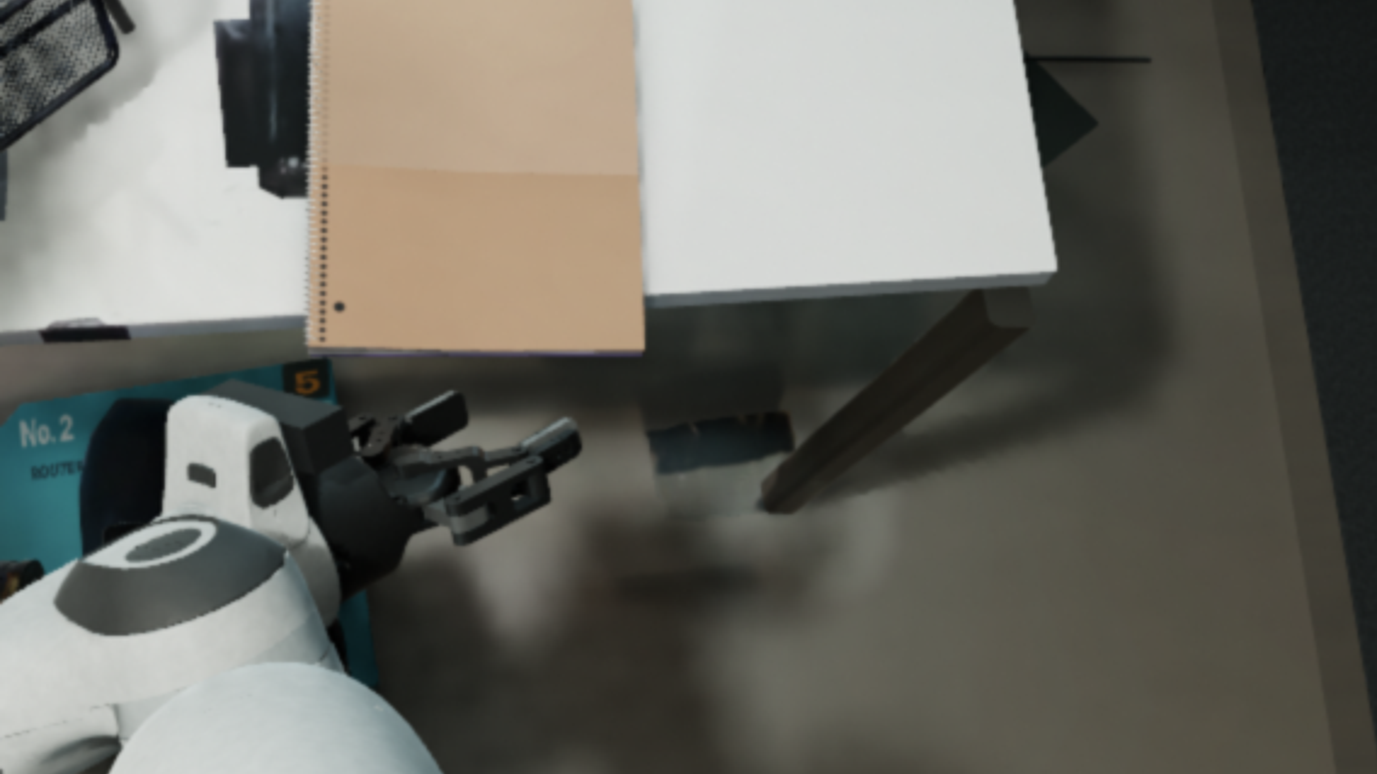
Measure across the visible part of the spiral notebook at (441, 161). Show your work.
Physical span ≈ 20.2 cm
Edges: (308, 161), (637, 161)
Apparent span = 637 − 308 = 329 px
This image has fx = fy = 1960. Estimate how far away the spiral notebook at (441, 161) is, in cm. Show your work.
Distance = focal length × physical span / apparent span = 1960 × 20.2 / 329 = 120.3 cm
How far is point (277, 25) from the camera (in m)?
1.24
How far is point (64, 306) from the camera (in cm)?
116.1
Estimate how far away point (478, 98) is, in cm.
124.9
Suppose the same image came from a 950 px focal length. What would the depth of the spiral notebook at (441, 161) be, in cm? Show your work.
Distance = focal length × physical span / apparent span = 950 × 20.2 / 329 = 58.3 cm
